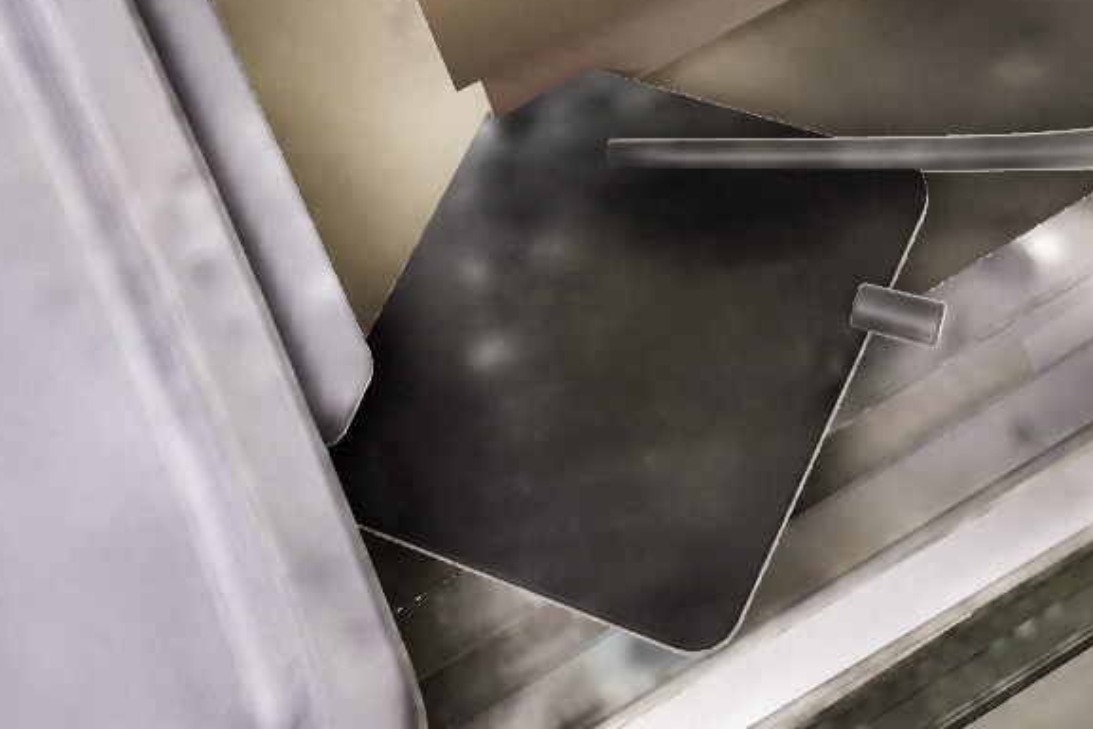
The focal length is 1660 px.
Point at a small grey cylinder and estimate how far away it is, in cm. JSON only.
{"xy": [895, 315], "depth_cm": 34.8}
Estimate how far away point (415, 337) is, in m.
0.38
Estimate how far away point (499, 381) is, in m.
0.37
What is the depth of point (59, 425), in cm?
34.5
